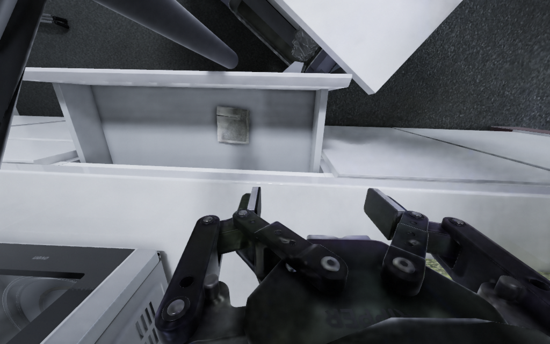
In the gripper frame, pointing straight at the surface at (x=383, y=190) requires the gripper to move down.
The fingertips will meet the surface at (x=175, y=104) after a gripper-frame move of 26.3 cm to the left, 7.4 cm up and 32.4 cm forward.
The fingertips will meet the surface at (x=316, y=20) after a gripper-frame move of 4.4 cm to the right, 21.3 cm up and 25.4 cm forward.
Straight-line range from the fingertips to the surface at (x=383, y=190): 18.2 cm.
